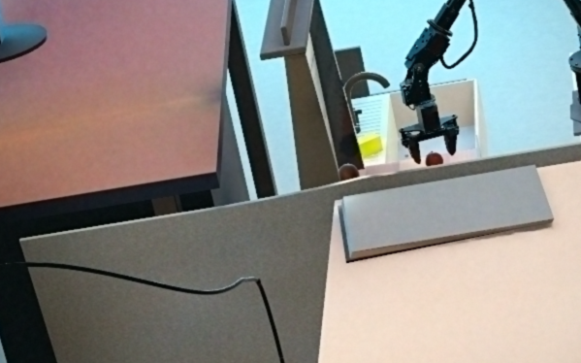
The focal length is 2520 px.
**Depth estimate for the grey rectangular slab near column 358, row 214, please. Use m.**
Looks like 3.82 meters.

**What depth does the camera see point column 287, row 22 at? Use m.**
The depth is 4.03 meters.

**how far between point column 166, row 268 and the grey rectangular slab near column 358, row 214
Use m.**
Close to 0.37 meters.

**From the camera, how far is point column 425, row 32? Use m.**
About 4.18 meters.

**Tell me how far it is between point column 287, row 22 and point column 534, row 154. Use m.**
Roughly 0.46 meters in a straight line.

